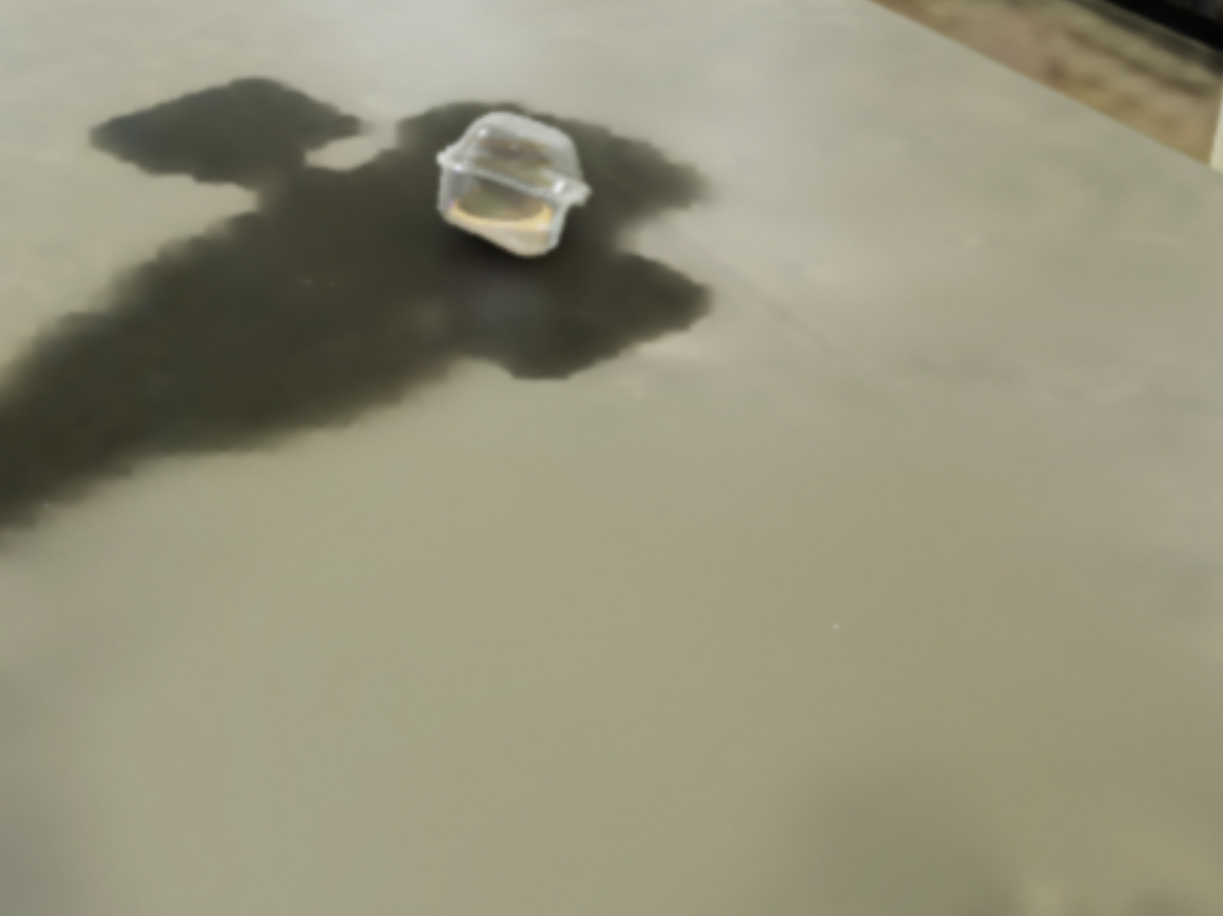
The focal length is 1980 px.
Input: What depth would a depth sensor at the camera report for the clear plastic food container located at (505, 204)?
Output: 57.0 cm, roughly.
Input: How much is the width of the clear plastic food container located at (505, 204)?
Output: About 3.9 cm.
